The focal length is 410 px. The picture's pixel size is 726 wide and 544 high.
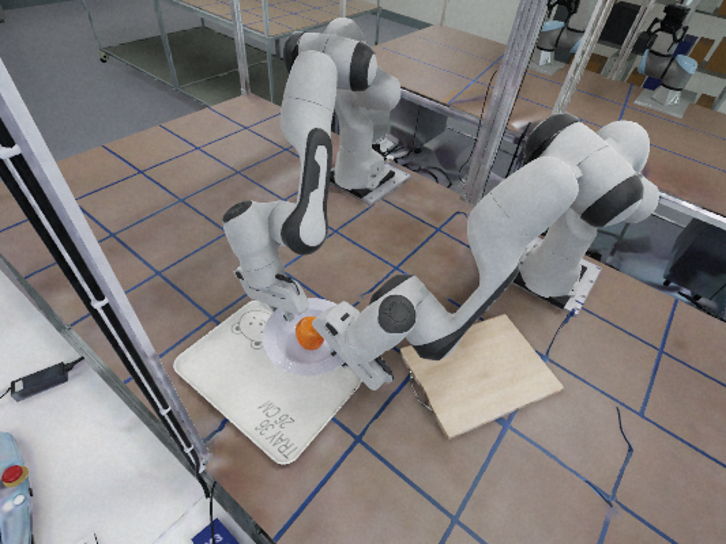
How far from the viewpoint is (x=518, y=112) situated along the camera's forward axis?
82.42 inches

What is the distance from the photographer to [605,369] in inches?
41.54

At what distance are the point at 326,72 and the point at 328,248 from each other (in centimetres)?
55.4

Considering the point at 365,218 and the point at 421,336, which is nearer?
the point at 421,336

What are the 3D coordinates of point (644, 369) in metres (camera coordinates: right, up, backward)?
(0.737, -0.254, -1.064)

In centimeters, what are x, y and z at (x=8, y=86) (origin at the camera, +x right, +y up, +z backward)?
(-25.5, 13.4, -30.1)

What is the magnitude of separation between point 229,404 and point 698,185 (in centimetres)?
201.4

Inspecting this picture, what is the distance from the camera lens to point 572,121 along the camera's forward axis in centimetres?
68.5

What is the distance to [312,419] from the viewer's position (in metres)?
0.91

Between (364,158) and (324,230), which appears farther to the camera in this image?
(364,158)

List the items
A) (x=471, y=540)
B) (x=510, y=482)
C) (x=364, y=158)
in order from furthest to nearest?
(x=364, y=158)
(x=510, y=482)
(x=471, y=540)

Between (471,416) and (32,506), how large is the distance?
2.956ft

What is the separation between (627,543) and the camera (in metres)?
0.78

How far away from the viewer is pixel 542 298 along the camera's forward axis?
1.19 m

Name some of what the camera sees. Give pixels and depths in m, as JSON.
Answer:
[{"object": "wooden cutting board", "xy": [511, 381], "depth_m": 0.992}, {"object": "power brick", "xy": [23, 392], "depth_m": 0.964}]

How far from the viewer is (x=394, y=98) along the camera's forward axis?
123.1 cm

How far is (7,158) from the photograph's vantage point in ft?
1.06

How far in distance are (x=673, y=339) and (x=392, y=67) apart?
198.0 cm
